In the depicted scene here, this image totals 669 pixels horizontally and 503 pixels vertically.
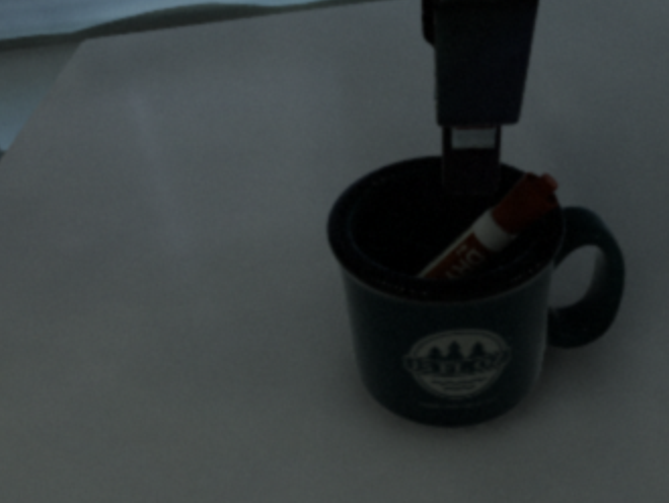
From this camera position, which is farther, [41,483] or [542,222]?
[41,483]

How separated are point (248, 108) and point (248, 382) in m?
0.33

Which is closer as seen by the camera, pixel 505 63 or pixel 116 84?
pixel 505 63

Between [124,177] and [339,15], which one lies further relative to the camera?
[339,15]

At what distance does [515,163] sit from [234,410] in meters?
0.28

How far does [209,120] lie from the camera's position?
0.61 m

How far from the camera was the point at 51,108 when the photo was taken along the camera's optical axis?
673mm

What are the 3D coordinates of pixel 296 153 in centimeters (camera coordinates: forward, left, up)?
(55.1, 3.0, 7.9)

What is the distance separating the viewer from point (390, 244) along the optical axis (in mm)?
361

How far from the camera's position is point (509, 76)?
8.04 inches

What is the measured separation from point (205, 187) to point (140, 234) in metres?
0.07

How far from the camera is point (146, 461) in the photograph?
33.7 centimetres

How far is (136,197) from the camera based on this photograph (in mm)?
525

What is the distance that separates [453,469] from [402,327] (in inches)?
2.90

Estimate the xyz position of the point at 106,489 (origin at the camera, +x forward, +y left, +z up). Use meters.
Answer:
(0.327, 0.106, -0.110)

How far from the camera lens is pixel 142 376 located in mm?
381

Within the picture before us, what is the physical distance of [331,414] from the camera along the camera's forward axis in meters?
0.35
